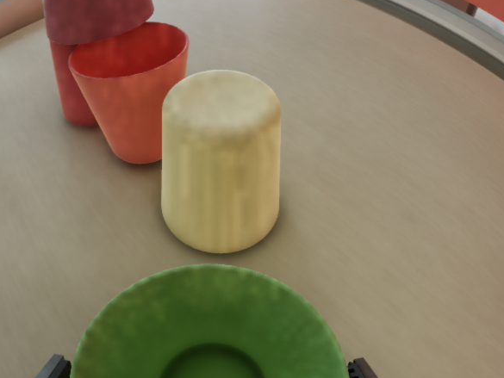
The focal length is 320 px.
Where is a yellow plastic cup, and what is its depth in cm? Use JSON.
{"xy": [228, 174], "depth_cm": 14.0}
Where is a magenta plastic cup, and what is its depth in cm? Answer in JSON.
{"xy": [74, 8], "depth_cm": 15.1}
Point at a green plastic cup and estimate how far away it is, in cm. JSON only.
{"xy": [177, 370], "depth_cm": 13.7}
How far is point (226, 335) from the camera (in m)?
0.131
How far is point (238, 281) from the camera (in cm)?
9.5
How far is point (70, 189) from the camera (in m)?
0.213
